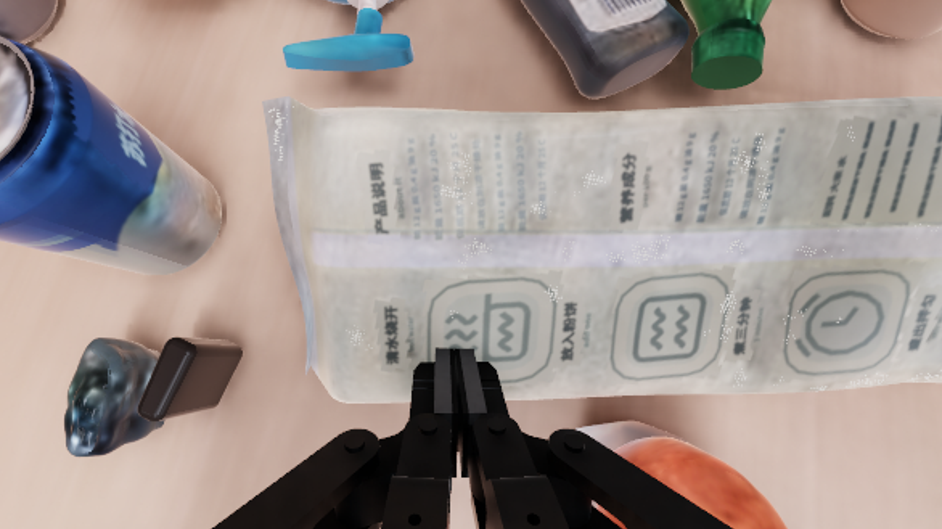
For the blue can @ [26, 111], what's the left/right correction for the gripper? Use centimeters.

12.9 left

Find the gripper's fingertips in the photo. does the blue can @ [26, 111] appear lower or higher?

higher

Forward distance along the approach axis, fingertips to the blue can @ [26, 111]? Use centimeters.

0.5

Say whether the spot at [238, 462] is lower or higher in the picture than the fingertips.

lower

